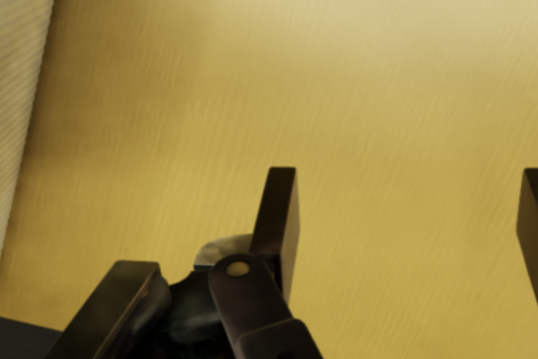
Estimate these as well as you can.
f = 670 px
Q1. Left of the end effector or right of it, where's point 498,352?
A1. Right

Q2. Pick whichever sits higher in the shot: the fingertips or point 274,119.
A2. Point 274,119

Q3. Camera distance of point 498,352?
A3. 51.5 cm

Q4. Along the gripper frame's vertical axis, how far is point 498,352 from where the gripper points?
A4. 29.4 cm down

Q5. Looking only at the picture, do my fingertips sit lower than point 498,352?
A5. No

